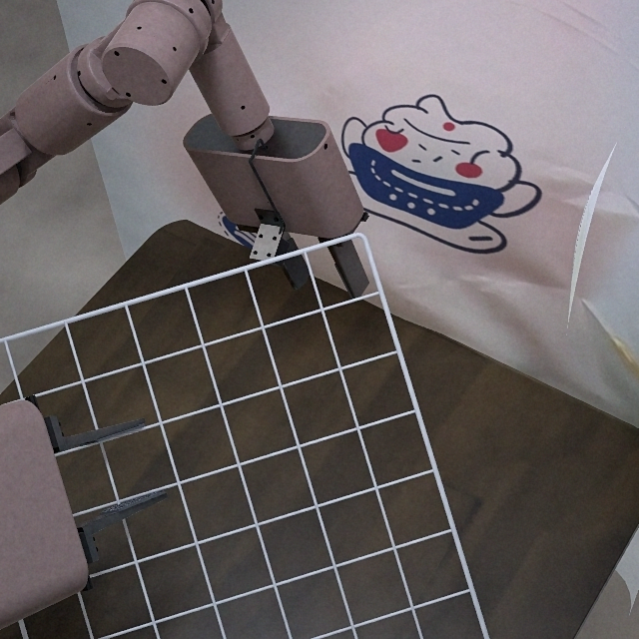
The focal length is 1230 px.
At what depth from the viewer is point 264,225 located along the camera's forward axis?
1115 millimetres

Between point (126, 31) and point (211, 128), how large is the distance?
20.0 centimetres

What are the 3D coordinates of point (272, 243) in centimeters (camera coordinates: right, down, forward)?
(-4.3, -6.9, 110.4)

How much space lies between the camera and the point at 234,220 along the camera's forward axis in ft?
3.76

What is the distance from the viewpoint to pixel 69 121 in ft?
3.38

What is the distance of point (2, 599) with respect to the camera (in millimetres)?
837

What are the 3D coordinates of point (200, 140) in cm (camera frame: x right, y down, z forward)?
(-10.6, -16.0, 109.5)

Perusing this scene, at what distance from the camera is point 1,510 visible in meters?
0.85

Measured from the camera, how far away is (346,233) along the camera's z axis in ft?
3.56

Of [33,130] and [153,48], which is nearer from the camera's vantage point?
[153,48]

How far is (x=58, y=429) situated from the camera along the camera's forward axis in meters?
0.91

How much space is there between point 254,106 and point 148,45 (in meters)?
0.15

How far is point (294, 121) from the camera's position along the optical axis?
1.06 m

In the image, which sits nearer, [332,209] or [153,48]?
[153,48]

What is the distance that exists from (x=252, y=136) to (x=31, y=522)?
0.38 meters

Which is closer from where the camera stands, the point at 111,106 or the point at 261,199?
the point at 111,106

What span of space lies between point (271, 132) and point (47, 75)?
19.4 cm
